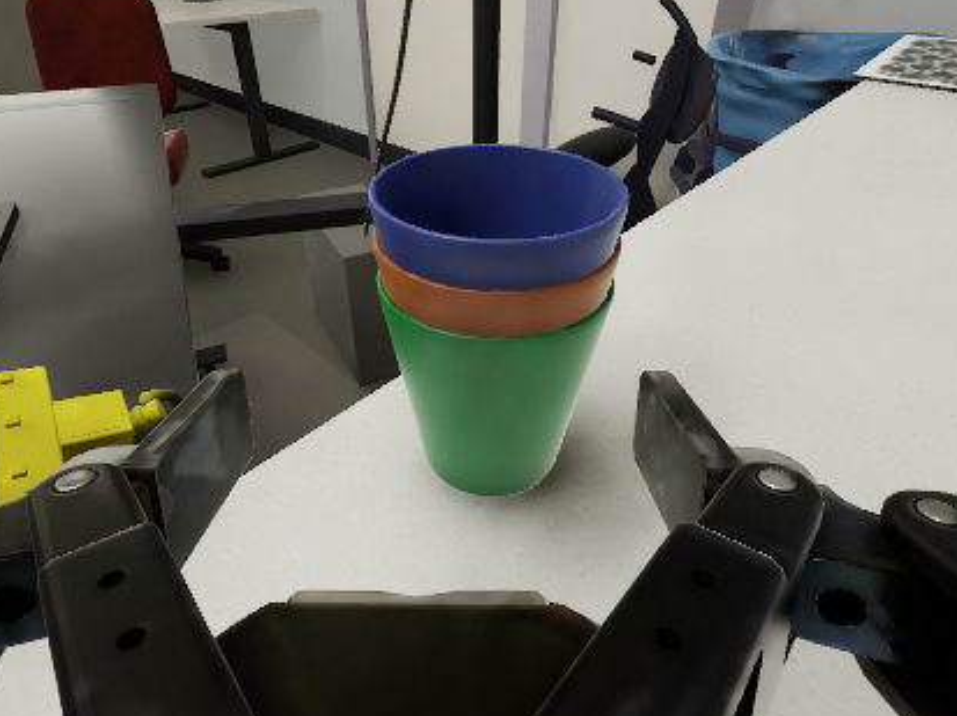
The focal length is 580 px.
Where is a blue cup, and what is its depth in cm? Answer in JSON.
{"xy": [457, 195], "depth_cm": 21.2}
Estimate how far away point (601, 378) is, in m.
0.270
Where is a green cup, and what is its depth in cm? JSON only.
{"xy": [492, 402], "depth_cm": 17.5}
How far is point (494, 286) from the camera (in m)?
0.151
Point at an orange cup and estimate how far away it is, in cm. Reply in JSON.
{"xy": [485, 313], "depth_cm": 15.5}
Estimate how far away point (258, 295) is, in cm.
193.9
